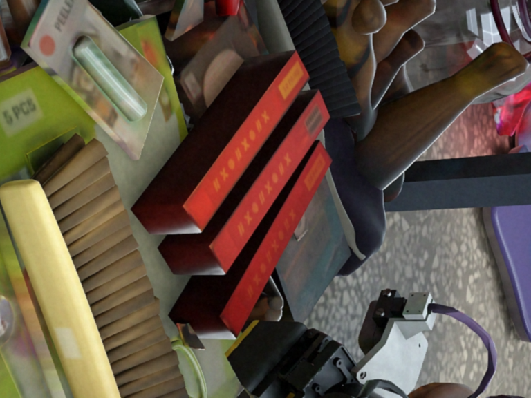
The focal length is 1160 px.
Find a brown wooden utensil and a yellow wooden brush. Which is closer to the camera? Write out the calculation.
Brown wooden utensil: pixel (399, 124), depth ≈ 122.1 cm
Yellow wooden brush: pixel (75, 288), depth ≈ 78.7 cm
Compare the depths: 78.7 < 122.1
Closer to the camera: yellow wooden brush
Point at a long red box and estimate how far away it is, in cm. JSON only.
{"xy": [197, 162], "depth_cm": 89.7}
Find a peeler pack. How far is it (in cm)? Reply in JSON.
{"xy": [79, 59], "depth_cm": 84.0}
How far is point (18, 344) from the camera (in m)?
0.807
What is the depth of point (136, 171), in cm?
89.5
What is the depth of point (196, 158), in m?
0.903
